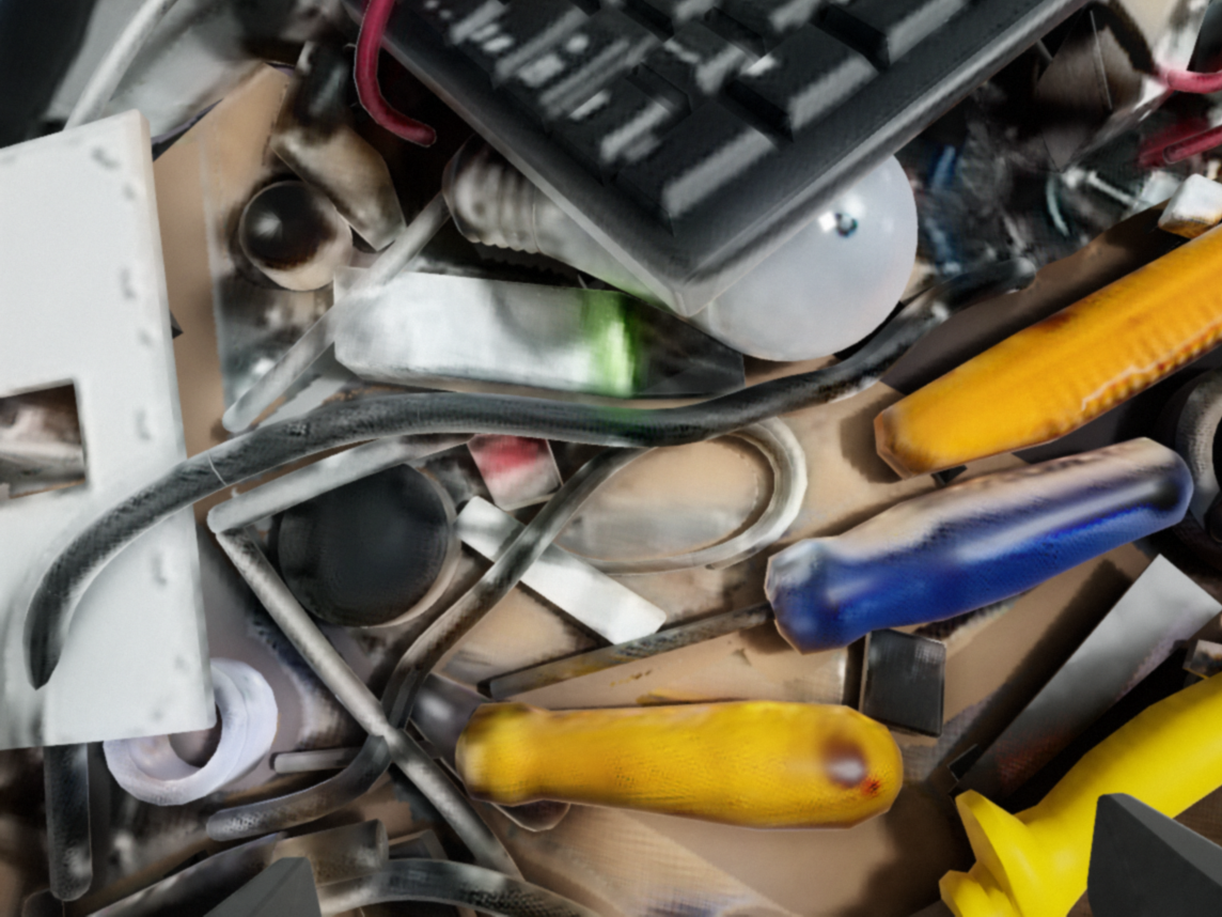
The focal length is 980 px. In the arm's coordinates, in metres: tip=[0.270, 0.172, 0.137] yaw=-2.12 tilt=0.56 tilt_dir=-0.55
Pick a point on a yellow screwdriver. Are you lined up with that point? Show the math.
Yellow screwdriver: at (647, 748)
Where the gripper would land: (697, 758)
Offset right in the image ≈ -0.010 m
Offset up in the image ≈ 0.002 m
Image right, in the arm's axes = (cos(yaw), sin(yaw)) = (cos(-2.12), sin(-2.12)) = (-0.522, -0.853)
Image up, in the arm's axes = (-sin(yaw), cos(yaw)) = (0.853, -0.522)
Move = offset right × image right + offset up × image up = -0.010 × (-0.522, -0.853) + 0.002 × (0.853, -0.522) = (0.007, 0.007) m
New position = tip + move = (0.270, 0.172) + (0.007, 0.007) = (0.277, 0.179) m
Length of the move = √(0.007² + 0.007²) = 0.010 m
Lined up (within 0.02 m)? 0.010 < 0.02, so yes
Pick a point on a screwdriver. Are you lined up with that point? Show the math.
Screwdriver: at (892, 556)
Where the gripper would land: (697, 758)
Offset right in the image ≈ 0.041 m
Offset up in the image ≈ 0.038 m
Image right, in the arm's axes = (cos(yaw), sin(yaw)) = (cos(-2.12), sin(-2.12)) = (-0.522, -0.853)
Image up, in the arm's axes = (-sin(yaw), cos(yaw)) = (0.853, -0.522)
Move = offset right × image right + offset up × image up = 0.041 × (-0.522, -0.853) + 0.038 × (0.853, -0.522) = (0.011, -0.055) m
New position = tip + move = (0.270, 0.172) + (0.011, -0.055) = (0.281, 0.117) m
Length of the move = √(0.011² + (-0.055)²) = 0.056 m
Lined up (within 0.02 m)? 0.056 ≥ 0.02, so no
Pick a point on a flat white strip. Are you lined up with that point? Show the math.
Flat white strip: at (628, 611)
Where the gripper would land: (697, 758)
Offset right in the image ≈ -0.013 m
Offset up in the image ≈ 0.029 m
Image right, in the arm's axes = (cos(yaw), sin(yaw)) = (cos(-2.12), sin(-2.12)) = (-0.522, -0.853)
Image up, in the arm's axes = (-sin(yaw), cos(yaw)) = (0.853, -0.522)
Move = offset right × image right + offset up × image up = -0.013 × (-0.522, -0.853) + 0.029 × (0.853, -0.522) = (0.032, -0.004) m
New position = tip + move = (0.270, 0.172) + (0.032, -0.004) = (0.302, 0.168) m
Length of the move = √(0.032² + (-0.004)²) = 0.032 m
Lined up (within 0.02 m)? 0.032 ≥ 0.02, so no
